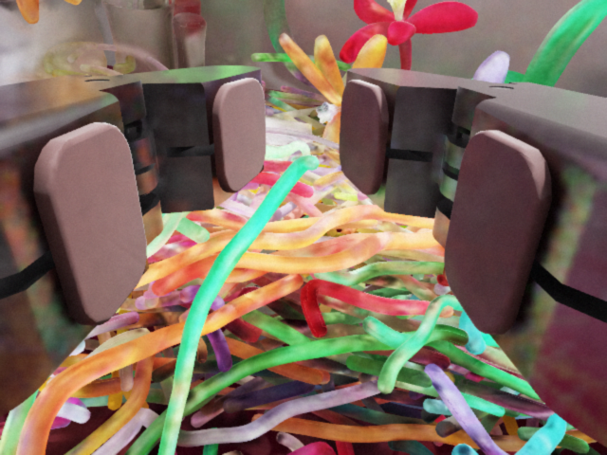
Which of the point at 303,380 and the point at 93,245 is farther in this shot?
the point at 303,380

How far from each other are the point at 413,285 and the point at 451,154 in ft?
0.34

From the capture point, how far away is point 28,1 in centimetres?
26.8

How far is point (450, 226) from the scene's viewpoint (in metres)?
0.07

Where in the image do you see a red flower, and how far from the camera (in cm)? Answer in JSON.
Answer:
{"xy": [452, 12], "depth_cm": 24.8}

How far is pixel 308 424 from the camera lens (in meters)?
0.18

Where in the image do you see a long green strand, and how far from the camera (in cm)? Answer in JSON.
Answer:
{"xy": [182, 391], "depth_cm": 13.1}

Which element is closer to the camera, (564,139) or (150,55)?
(564,139)

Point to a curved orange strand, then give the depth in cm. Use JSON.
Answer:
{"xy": [60, 393], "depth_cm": 10.6}

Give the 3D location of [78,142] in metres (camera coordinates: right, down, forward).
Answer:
(-0.031, -0.012, 0.056)

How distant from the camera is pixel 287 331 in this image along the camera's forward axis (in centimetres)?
15.6

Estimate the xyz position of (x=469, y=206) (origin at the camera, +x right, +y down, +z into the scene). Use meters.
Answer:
(0.027, -0.004, 0.068)

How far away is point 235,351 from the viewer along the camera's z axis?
0.16 metres

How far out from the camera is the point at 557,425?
148mm

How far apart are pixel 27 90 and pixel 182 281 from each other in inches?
3.25

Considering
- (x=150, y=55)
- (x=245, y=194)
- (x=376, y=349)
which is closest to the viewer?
(x=376, y=349)

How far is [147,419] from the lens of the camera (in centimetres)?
16.0

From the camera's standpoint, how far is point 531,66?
0.29 meters

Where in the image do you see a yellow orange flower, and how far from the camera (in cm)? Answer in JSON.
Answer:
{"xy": [326, 67], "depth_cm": 28.0}

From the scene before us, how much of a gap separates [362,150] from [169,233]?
0.08m

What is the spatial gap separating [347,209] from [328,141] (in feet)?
0.33
